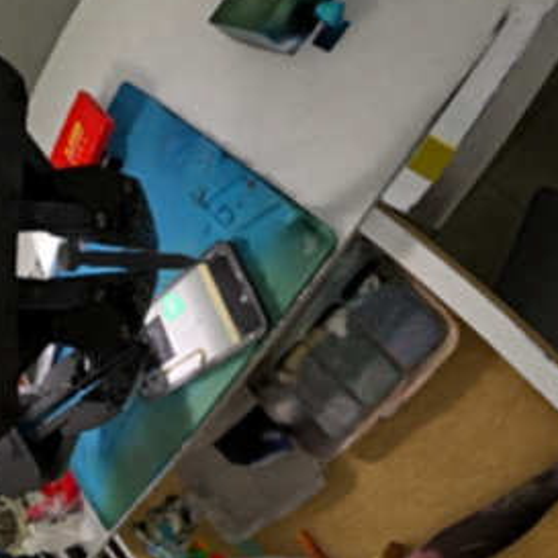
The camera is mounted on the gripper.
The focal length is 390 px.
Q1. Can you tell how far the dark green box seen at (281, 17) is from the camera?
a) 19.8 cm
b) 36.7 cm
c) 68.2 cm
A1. a

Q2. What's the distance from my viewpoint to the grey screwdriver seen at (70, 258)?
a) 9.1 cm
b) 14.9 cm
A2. b

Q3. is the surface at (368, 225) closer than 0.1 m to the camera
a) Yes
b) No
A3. b

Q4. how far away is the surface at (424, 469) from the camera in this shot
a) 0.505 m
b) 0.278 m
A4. b

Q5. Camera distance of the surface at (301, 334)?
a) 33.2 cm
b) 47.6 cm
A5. a

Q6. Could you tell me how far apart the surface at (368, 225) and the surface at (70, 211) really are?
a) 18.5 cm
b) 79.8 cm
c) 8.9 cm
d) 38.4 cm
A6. a

